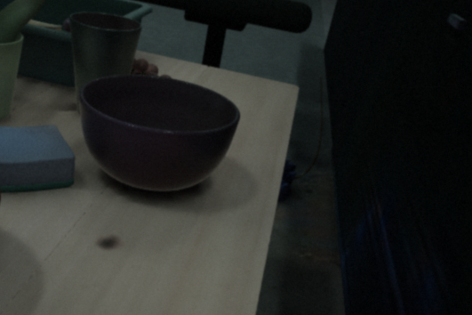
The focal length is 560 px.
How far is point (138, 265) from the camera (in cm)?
39.7
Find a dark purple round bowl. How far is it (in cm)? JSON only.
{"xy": [161, 135], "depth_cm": 42.6}
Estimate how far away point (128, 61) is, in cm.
58.8
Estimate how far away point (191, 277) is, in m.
0.396
